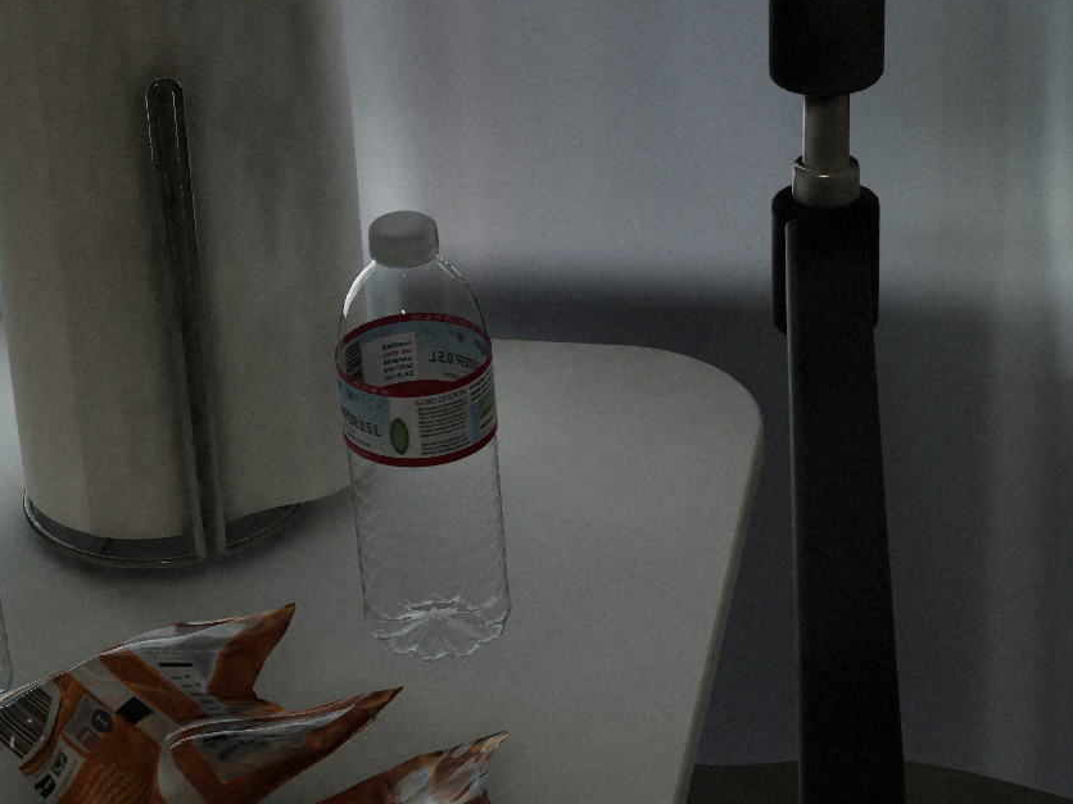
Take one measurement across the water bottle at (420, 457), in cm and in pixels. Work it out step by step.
Physical size ≈ 6.2 cm
Opposite edges: (349, 464), (497, 450)
Apparent size = √((497 − 349)² + (464 − 450)²) = 149 px
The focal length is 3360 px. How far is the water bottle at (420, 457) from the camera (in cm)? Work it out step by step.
Distance from the camera = focal length × physical size ÷ apparent size = 3360 × 6.2 ÷ 149 = 139.8 cm
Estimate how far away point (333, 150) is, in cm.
144.4
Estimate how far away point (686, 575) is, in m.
1.469
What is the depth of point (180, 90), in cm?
137.5
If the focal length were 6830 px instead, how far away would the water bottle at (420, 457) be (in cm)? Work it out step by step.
Distance from the camera = focal length × physical size ÷ apparent size = 6830 × 6.2 ÷ 149 = 284.2 cm
